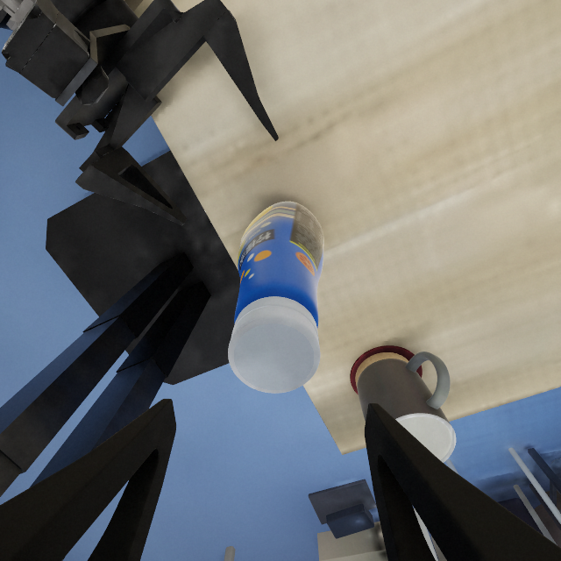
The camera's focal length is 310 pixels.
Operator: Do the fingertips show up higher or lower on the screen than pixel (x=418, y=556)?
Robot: Higher
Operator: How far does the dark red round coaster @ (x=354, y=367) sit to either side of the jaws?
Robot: Right by 9.3 centimeters
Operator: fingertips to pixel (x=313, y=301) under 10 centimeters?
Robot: Yes
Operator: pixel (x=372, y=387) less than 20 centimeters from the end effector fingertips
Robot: No
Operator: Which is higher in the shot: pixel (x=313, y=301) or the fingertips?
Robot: Pixel (x=313, y=301)
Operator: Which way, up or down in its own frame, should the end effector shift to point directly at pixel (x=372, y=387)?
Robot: Down
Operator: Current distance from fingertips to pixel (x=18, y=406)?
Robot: 39.5 centimeters
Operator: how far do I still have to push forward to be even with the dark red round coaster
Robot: 24.3 centimeters
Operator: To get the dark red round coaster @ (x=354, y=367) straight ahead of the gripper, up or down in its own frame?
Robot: Down
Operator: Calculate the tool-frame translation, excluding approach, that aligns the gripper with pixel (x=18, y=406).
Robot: Left by 29.6 centimeters and down by 18.5 centimeters
